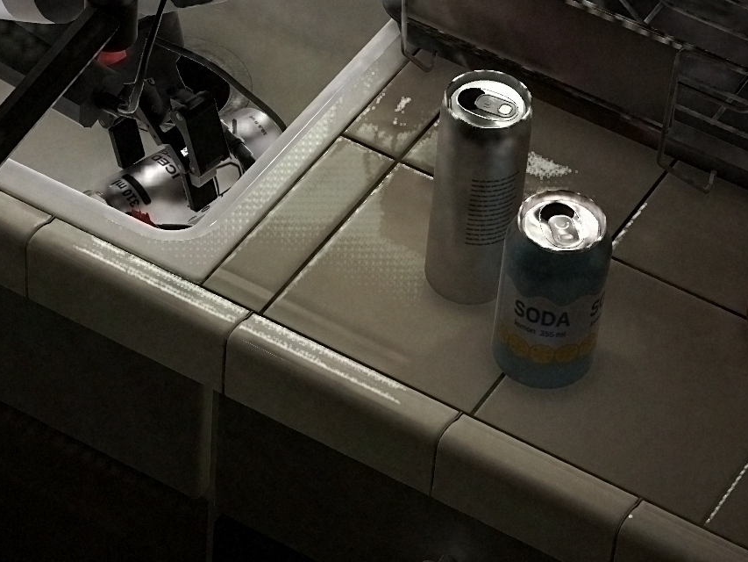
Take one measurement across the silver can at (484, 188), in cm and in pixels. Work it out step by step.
True span ~ 5.7 cm
Opposite edges: (433, 182), (523, 193)
Span in pixels = sqrt((523 - 433)**2 + (193 - 182)**2) = 91 px
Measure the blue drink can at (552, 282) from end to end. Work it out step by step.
True span ~ 12.8 cm
Opposite edges: (535, 388), (567, 190)
Span in pixels = sqrt((567 - 535)**2 + (388 - 190)**2) = 201 px
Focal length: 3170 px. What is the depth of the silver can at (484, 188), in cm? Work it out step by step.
Distance = focal length * true span / span in pixels = 3170 * 5.7 / 91 = 198.6 cm
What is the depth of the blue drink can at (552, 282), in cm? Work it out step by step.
Distance = focal length * true span / span in pixels = 3170 * 12.8 / 201 = 201.9 cm
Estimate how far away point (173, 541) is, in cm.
221.1
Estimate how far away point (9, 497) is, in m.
2.28
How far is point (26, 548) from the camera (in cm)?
231.1
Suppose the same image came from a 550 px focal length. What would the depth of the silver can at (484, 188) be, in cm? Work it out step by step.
Distance = focal length * true span / span in pixels = 550 * 5.7 / 91 = 34.5 cm
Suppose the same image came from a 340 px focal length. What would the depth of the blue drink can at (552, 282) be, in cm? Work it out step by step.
Distance = focal length * true span / span in pixels = 340 * 12.8 / 201 = 21.7 cm
